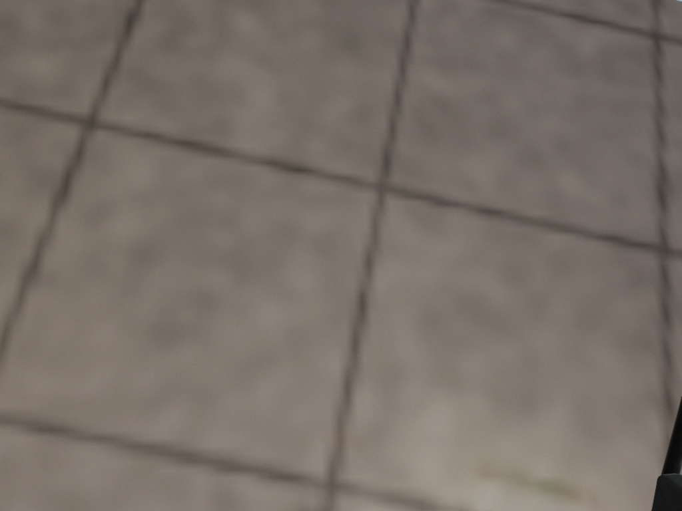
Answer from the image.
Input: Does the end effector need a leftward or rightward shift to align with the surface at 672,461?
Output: Right
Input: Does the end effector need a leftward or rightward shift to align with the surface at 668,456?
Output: Right
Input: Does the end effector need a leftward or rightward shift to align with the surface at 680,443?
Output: Right
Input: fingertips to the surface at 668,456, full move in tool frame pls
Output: 6.2 inches right; 6.0 inches down; 7.7 inches forward
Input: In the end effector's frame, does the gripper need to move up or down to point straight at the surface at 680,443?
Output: Down
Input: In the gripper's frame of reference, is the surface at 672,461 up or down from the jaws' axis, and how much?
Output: 6.1 inches down
